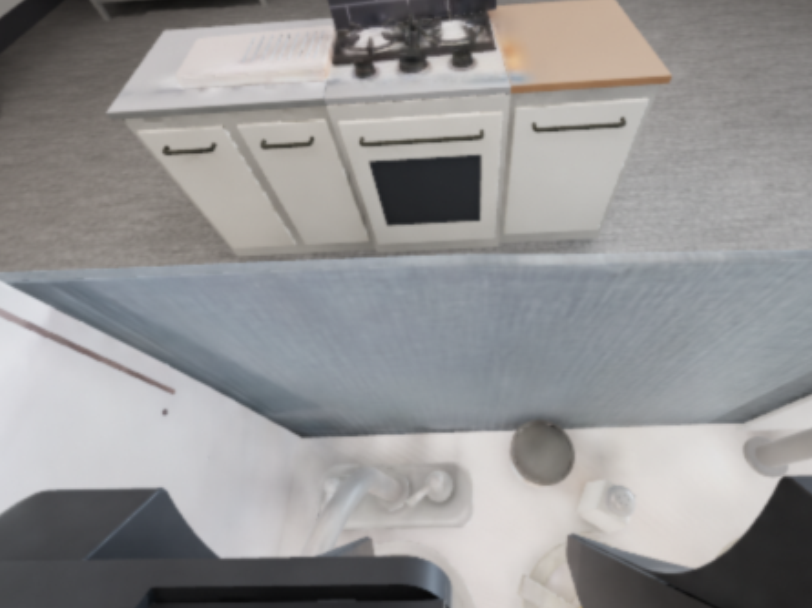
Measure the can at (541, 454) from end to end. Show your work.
Real span ≈ 6.4 cm
Opposite edges: (541, 419), (541, 487)
Span in the image = 487 - 419 = 68 px
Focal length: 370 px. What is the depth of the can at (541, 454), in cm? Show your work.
Distance = focal length · real span / span in the image = 370 · 6.4 / 68 = 34.8 cm
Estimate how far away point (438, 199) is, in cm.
101.8
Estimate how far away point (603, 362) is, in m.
0.265
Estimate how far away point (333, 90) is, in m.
0.805
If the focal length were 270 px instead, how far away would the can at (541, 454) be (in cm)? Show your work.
Distance = focal length · real span / span in the image = 270 · 6.4 / 68 = 25.4 cm
